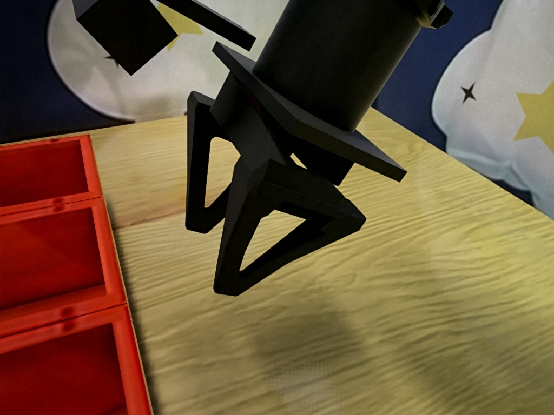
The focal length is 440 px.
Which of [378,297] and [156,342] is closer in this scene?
[156,342]

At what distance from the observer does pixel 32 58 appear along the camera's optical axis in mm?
504

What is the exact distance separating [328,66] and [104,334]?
176mm

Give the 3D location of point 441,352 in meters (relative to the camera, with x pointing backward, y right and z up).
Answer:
(-0.314, 0.117, -0.103)

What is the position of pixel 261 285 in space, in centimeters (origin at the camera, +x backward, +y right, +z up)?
(-36.1, -1.3, -6.3)

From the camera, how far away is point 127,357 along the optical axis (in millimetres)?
214

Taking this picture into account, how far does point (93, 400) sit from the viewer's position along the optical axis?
10.05 inches

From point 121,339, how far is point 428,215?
0.330m

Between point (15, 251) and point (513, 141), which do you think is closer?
point (15, 251)

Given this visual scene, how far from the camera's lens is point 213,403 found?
0.907ft

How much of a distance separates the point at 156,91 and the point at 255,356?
41.2 cm

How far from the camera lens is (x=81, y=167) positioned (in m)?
0.408

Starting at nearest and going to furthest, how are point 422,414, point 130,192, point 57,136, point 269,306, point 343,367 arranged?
point 422,414 < point 343,367 < point 269,306 < point 130,192 < point 57,136

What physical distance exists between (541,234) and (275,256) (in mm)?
336

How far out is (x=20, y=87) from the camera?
515 millimetres

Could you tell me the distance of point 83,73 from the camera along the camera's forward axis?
1.765 feet

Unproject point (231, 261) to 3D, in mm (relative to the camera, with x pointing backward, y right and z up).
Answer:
(-209, -21, -25)

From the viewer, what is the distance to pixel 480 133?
0.525 m

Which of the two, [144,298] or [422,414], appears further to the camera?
[144,298]

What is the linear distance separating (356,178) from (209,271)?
0.711 feet

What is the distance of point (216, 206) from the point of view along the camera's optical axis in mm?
262

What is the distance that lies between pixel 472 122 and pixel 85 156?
0.435m

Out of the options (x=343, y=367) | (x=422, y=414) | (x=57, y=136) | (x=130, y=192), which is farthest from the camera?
(x=57, y=136)
